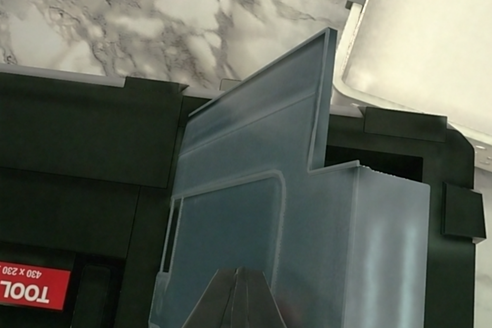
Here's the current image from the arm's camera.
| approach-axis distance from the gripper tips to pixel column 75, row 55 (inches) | 12.0 |
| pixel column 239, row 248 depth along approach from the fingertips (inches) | 0.8 |
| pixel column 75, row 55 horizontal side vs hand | left |
